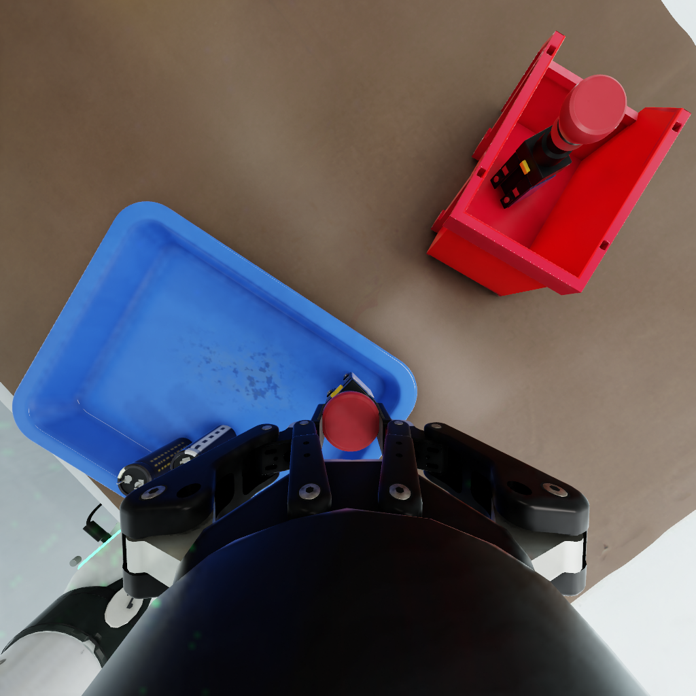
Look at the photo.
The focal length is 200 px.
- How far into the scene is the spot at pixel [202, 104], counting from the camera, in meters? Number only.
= 0.214
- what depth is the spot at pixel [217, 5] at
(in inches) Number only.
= 8.2
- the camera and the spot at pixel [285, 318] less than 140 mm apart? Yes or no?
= no
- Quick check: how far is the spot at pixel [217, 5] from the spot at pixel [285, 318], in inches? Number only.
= 13.0
